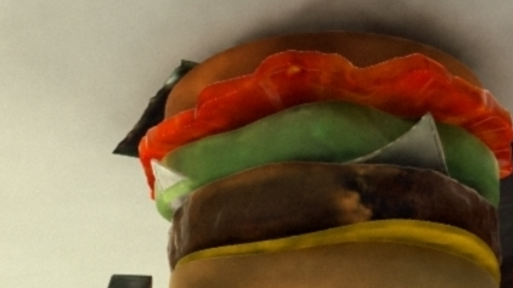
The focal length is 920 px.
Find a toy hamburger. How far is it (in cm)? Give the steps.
Pixel: (404, 152)
Edges: (165, 218), (498, 218)
Span in pixels = 498 - 165 = 333 px
Physical span: about 6.3 cm
Distance from the camera = focal length * physical span / span in pixels = 920 * 6.3 / 333 = 17.4 cm
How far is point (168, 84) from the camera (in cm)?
19.3
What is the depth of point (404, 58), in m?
0.161
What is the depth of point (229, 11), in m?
0.167
